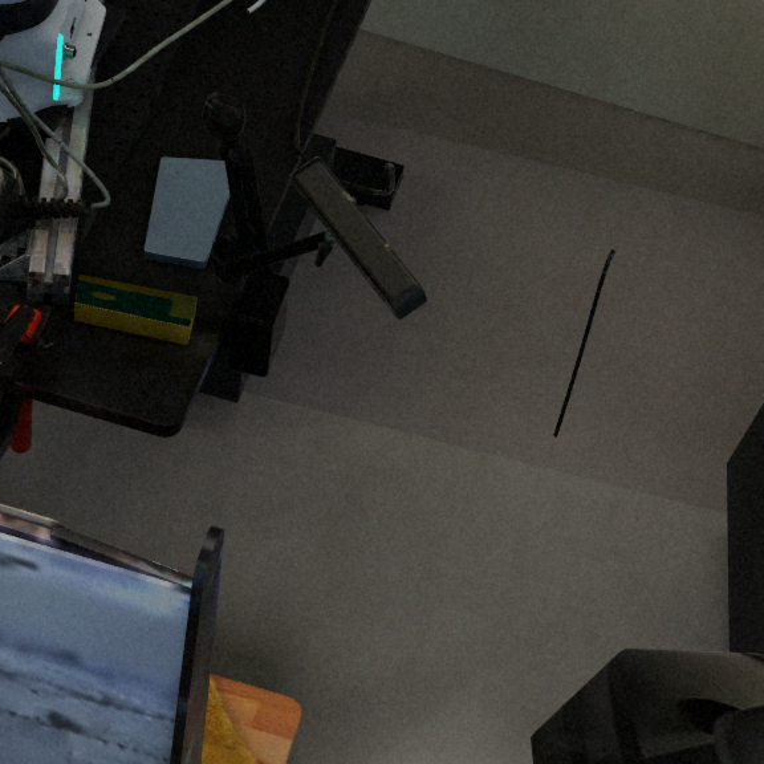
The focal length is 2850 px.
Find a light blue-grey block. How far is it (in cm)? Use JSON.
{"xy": [178, 226], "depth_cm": 282.2}
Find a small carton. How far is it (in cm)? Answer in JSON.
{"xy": [134, 317], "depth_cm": 272.0}
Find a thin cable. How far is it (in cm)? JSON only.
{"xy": [82, 166], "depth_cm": 274.2}
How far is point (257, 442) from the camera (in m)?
3.615
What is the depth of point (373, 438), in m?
3.636
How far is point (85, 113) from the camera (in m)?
2.860
